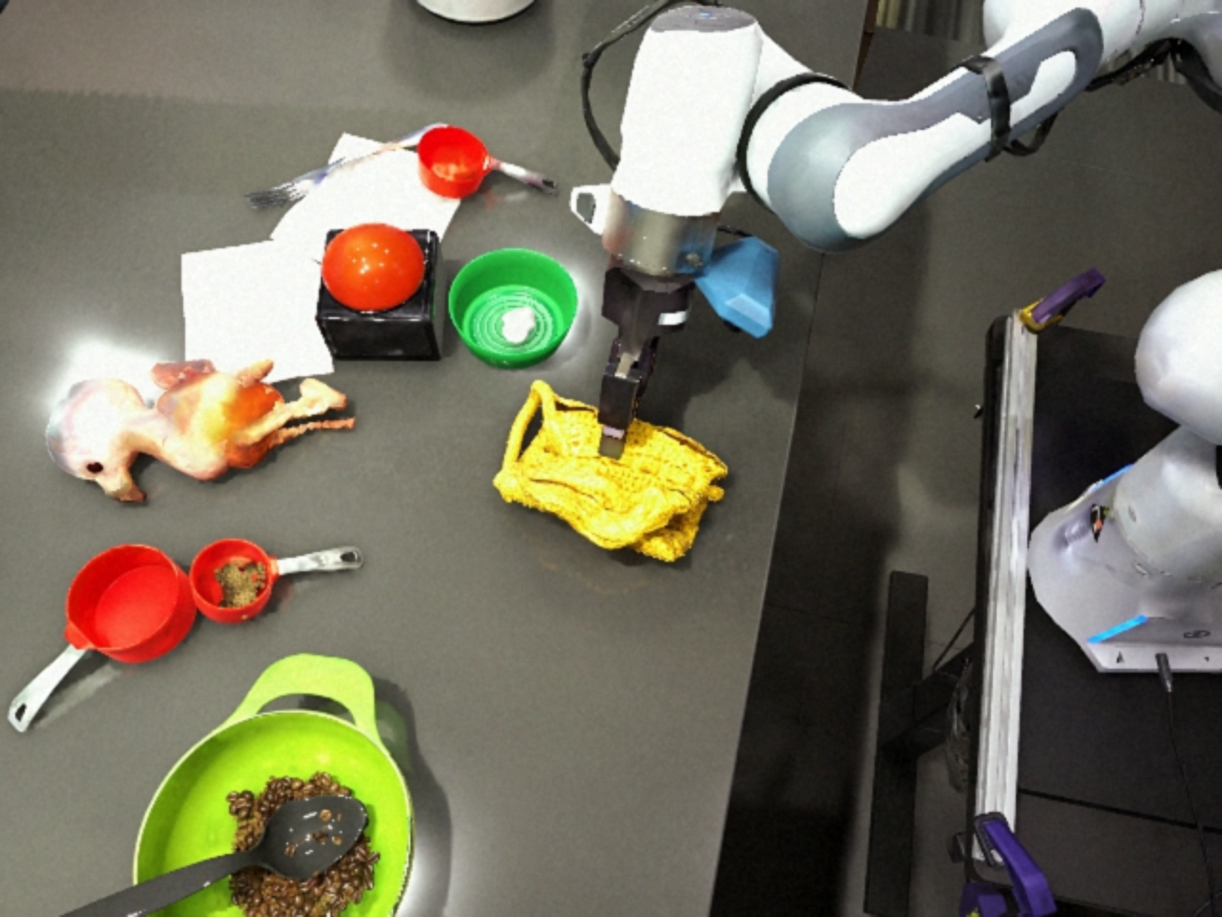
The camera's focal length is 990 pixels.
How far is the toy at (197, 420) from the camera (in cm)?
86.9
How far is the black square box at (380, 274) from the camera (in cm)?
92.6
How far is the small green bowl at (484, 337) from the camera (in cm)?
96.6
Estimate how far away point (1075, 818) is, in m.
0.87
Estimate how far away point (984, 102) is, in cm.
66.2
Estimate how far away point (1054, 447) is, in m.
1.00
